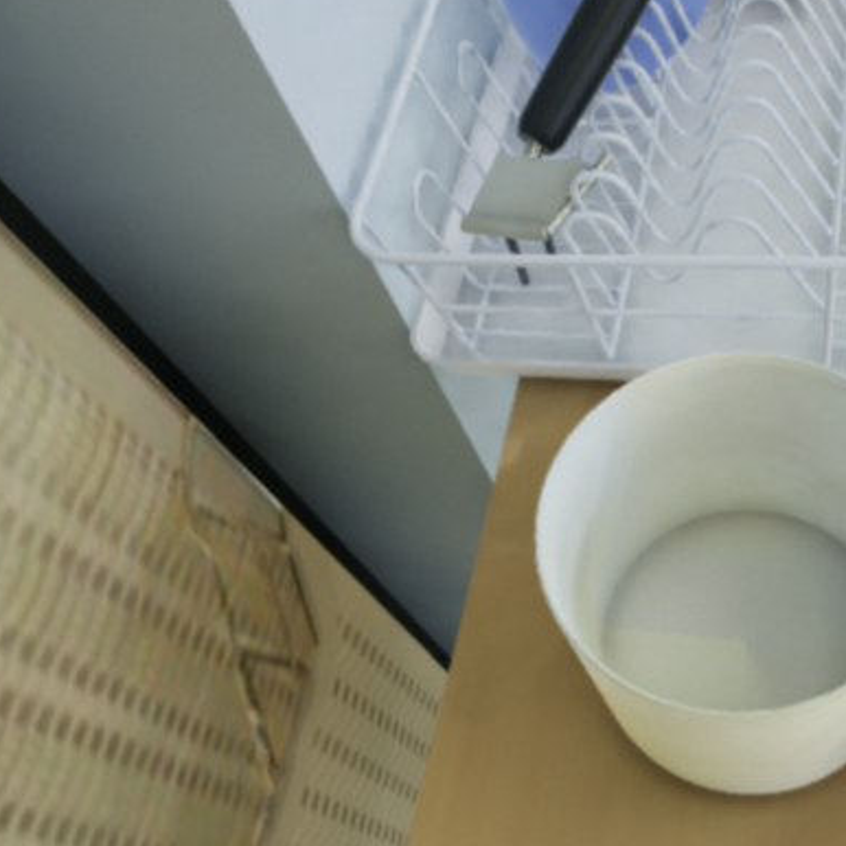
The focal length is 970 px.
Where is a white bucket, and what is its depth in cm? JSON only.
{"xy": [737, 610], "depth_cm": 42.6}
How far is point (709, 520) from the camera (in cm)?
44.7
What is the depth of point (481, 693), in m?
0.434
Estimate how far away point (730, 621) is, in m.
0.424
